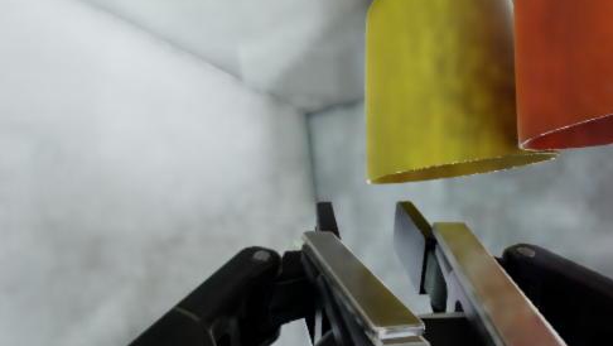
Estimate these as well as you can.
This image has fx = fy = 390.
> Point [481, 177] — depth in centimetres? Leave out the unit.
30.2
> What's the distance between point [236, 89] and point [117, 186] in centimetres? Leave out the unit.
12.0
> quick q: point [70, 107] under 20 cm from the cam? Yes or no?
Yes
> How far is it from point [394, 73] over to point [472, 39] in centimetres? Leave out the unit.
3.0
